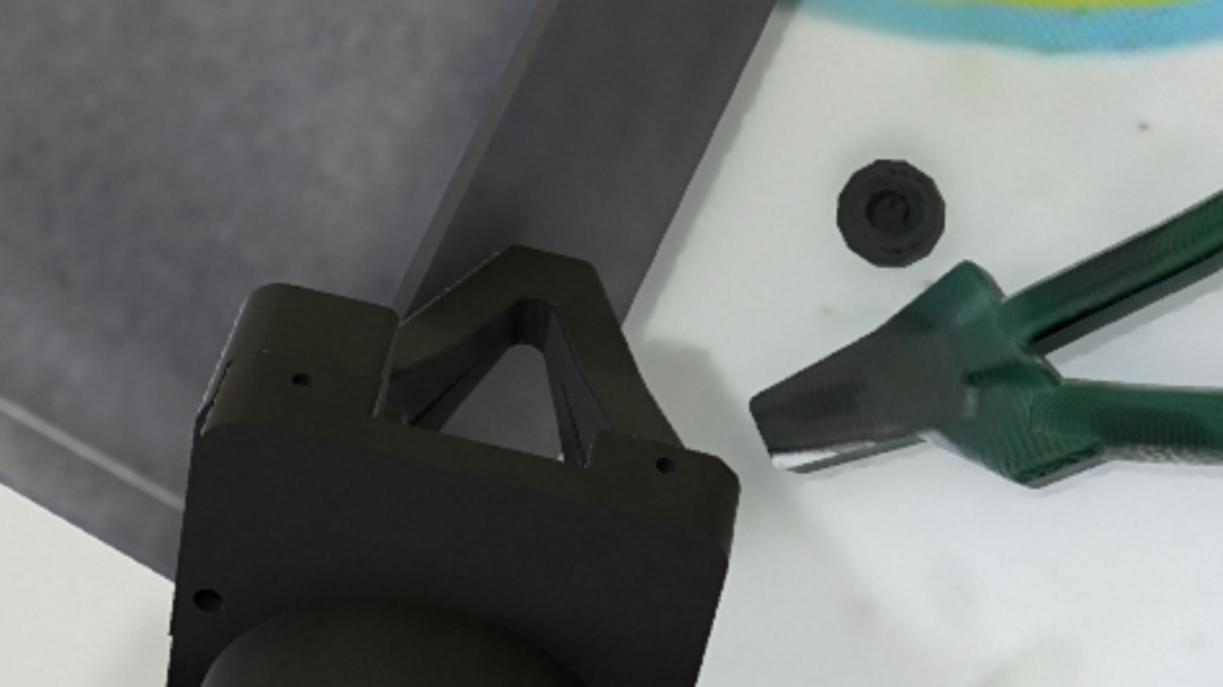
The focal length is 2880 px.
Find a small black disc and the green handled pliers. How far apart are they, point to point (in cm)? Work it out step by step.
Small black disc: pixel (905, 204), depth: about 50.7 cm
Green handled pliers: pixel (992, 392), depth: about 48.1 cm
Difference in the image plane: about 3.2 cm
Depth difference = 50.7 - 48.1 = 2.6 cm
Straight-line distance = sqrt(difference in the image plane^2 + depth difference^2) = sqrt(3.2^2 + 2.6^2) = 4.1 cm
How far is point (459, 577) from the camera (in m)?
0.349
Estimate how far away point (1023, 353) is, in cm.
48.0
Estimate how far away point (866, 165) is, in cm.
50.7
